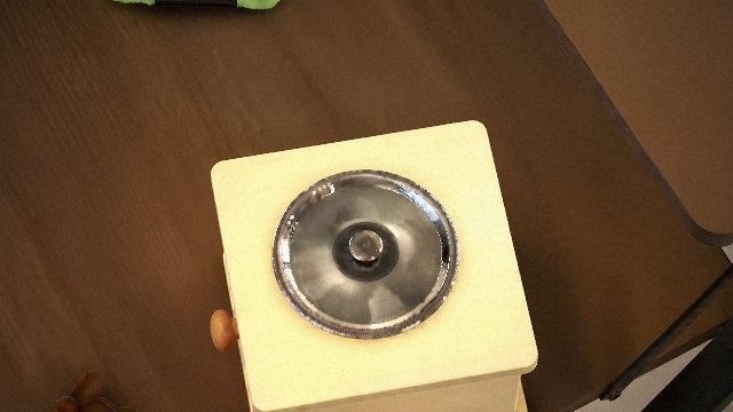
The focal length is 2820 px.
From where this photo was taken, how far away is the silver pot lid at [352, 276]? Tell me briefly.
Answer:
Close to 1.48 metres.
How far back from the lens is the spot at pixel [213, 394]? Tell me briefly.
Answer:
Looks like 1.57 metres.
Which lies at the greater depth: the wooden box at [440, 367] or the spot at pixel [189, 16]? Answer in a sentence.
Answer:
I'd go with the spot at pixel [189, 16].
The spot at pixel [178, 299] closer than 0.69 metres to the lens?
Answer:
No
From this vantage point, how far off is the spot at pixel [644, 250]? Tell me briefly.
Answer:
1.61 metres.
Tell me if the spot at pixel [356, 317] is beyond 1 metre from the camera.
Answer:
Yes
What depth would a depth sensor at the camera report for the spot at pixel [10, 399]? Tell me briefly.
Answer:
1.57 metres, roughly.
